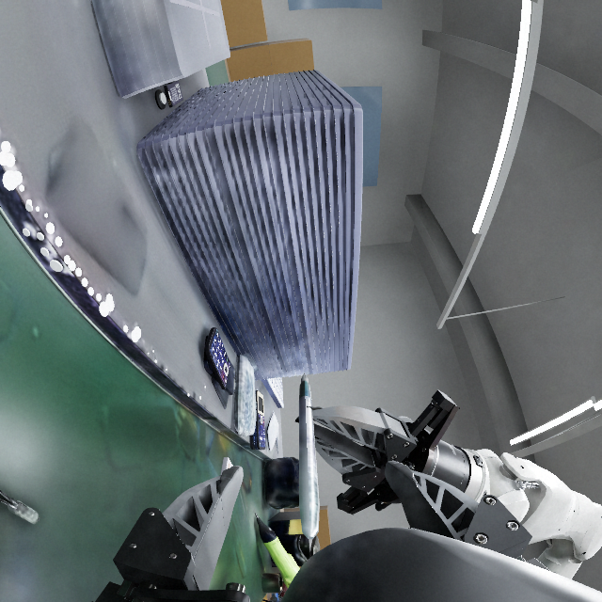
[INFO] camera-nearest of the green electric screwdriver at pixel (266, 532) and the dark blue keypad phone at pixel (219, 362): dark blue keypad phone
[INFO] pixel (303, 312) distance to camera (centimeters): 44.8
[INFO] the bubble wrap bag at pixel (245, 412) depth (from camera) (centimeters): 45.8
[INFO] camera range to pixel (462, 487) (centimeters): 20.2
